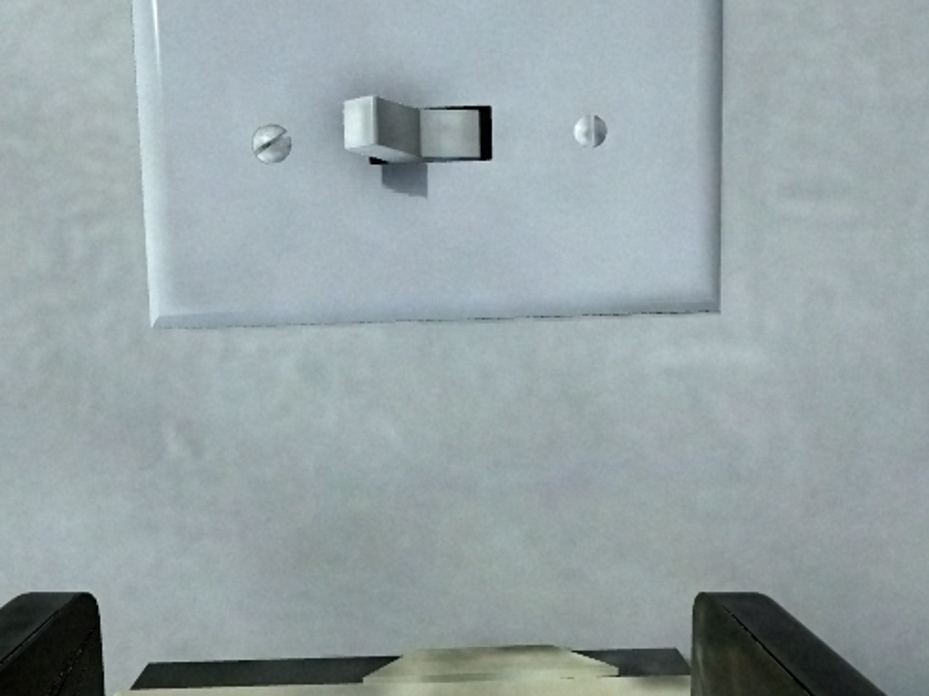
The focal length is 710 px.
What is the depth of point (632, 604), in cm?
14.8
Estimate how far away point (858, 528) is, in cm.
14.7
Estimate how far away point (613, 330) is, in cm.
14.3
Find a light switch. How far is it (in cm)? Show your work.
Position in the image: (422, 140)
Opposite edges: (411, 105), (411, 162)
Span in pixels = 162 − 105 = 57 px
True span ≈ 1.0 cm
Distance = focal length × true span ÷ span in pixels = 710 × 1.0 ÷ 57 = 12.5 cm
